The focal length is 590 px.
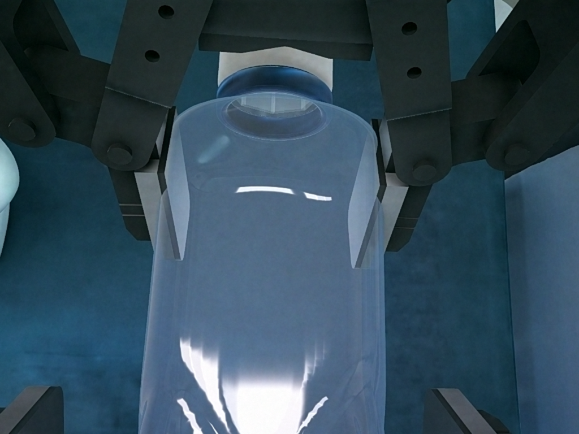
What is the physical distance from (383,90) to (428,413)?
3.10 inches

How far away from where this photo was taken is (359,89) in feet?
1.331

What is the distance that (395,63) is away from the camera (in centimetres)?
10.0

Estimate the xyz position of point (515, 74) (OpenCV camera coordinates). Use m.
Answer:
(0.050, -0.032, 0.132)

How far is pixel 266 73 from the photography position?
150 mm

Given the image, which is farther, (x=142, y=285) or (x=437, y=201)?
(x=437, y=201)

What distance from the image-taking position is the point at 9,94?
0.366ft

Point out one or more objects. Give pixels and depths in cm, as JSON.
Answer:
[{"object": "clear water bottle", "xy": [279, 273], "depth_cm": 12.3}]

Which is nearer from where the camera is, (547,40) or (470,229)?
(547,40)

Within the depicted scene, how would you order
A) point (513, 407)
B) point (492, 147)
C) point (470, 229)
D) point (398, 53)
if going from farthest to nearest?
point (470, 229) > point (513, 407) > point (492, 147) > point (398, 53)

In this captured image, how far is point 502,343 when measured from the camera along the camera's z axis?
35.7 cm

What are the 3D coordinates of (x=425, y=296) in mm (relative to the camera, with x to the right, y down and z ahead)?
(83, 49, 363)

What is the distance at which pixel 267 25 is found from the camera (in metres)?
0.101

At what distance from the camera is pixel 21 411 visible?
0.393ft

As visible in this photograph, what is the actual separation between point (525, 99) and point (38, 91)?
93 millimetres

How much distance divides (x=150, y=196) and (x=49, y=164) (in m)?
0.265

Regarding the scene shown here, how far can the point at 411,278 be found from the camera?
36.6cm

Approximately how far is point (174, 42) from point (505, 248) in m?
0.324
